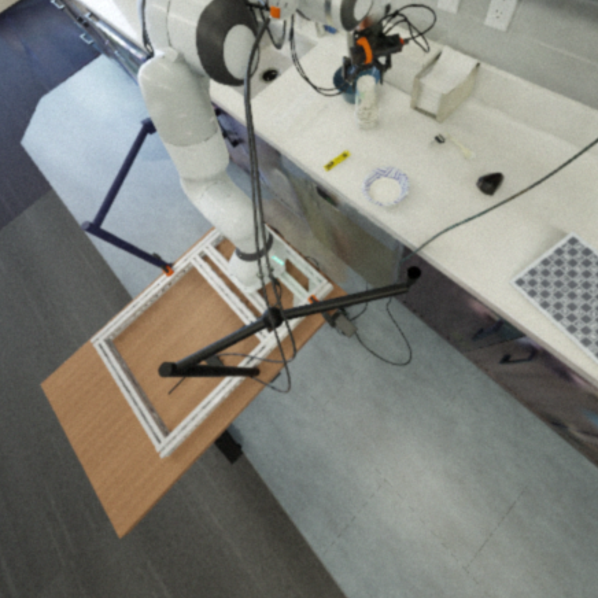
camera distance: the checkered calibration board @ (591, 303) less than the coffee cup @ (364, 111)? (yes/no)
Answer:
Yes
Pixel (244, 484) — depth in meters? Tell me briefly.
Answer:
From where the picture was taken, pixel (244, 484) is about 1.61 m away.
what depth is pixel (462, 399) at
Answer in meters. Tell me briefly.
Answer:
Pixel (462, 399) sits 1.40 m from the camera.
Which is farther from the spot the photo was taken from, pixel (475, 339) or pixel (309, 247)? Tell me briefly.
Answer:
From the camera's viewpoint, the farther of pixel (475, 339) and pixel (309, 247) is pixel (309, 247).
